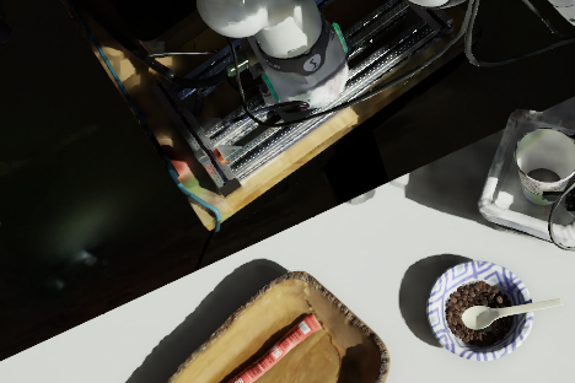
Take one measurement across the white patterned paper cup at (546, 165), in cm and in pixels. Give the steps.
Real size: about 8.8 cm
Edge pixels: (515, 146), (568, 180)
Apparent size = sqrt((568 - 515)^2 + (180 - 146)^2) = 63 px
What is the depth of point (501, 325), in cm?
112.6
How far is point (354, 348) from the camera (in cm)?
116.0
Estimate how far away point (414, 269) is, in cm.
120.8
